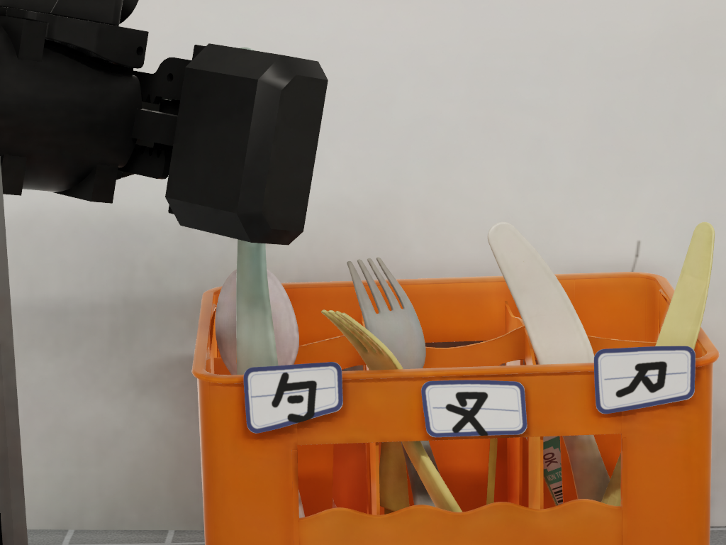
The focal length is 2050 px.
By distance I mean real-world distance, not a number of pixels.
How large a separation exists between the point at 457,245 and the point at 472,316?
46 millimetres

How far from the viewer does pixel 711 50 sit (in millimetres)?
884

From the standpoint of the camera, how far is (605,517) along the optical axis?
771mm

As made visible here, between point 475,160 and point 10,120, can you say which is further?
point 475,160

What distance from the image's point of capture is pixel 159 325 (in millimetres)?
933

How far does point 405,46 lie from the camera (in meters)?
0.89

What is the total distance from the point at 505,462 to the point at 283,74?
0.962 ft

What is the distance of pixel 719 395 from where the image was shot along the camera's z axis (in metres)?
0.92

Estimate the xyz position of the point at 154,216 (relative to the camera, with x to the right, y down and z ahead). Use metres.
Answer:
(-0.093, -0.025, 0.920)

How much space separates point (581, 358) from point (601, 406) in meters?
0.05

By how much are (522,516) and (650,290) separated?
5.89 inches

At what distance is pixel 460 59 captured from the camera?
0.89m

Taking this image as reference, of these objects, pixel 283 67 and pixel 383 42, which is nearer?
pixel 283 67

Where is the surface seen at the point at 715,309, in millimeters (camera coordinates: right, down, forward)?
(157, 16, 913)

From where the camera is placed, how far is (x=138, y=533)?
3.135 ft

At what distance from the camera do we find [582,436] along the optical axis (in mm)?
807

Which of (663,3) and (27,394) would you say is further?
(27,394)
